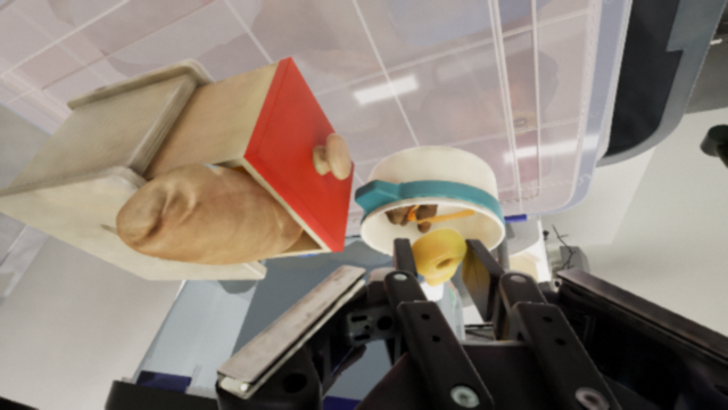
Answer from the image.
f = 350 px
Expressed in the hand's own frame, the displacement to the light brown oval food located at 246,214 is 4 inches to the left, 1 inch up and 1 inch forward.
